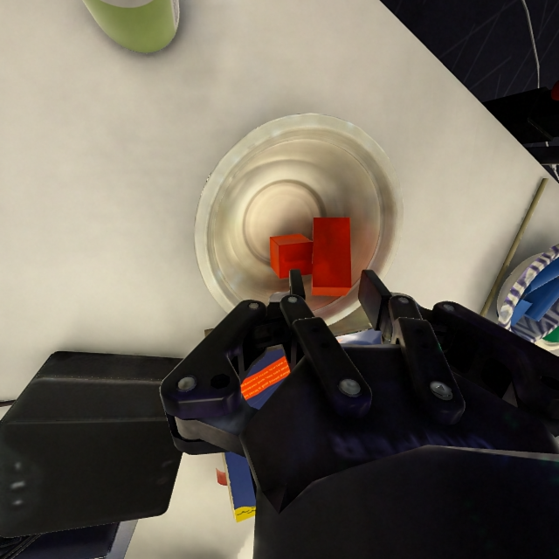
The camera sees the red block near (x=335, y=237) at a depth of 21 centimetres.
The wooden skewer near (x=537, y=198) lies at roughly 31 centimetres from the camera.
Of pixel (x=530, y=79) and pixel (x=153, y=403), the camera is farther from pixel (x=530, y=79).
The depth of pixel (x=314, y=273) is 20 centimetres.
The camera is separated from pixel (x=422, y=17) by 88 centimetres.
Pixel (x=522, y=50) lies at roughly 103 centimetres from the camera.
